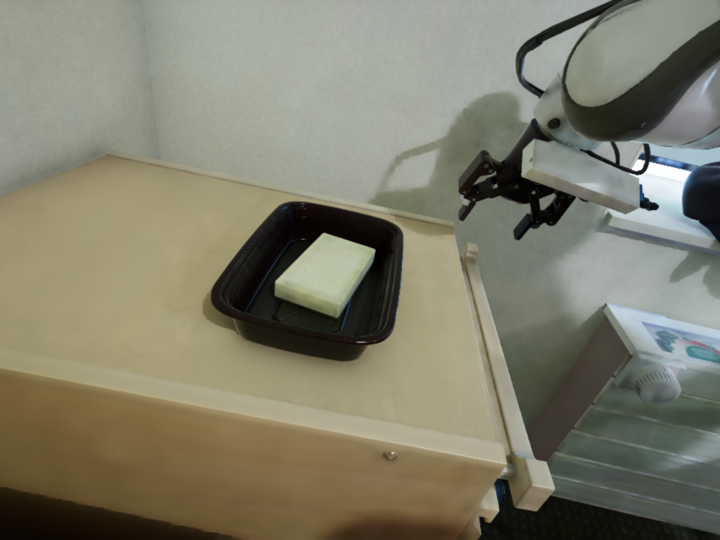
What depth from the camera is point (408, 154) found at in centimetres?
63.9

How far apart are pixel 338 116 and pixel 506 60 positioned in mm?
262

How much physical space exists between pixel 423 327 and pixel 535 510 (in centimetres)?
17.2

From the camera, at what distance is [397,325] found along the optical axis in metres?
0.38

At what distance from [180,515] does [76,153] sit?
47.3 cm

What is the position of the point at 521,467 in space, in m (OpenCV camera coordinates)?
(0.128, 0.156, 0.302)

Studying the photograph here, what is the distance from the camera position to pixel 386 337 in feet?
0.97

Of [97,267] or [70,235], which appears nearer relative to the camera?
[97,267]

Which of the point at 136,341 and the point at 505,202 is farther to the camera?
the point at 505,202

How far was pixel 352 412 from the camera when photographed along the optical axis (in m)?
0.29

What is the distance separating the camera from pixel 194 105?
65.3cm

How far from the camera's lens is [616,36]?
0.27 meters

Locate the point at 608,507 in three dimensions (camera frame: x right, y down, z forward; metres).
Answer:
(0.555, 0.530, 0.845)

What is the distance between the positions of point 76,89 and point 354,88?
37.2 cm

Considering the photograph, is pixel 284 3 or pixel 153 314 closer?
pixel 153 314

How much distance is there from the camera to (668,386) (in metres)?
0.59

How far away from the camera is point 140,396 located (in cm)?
26.8
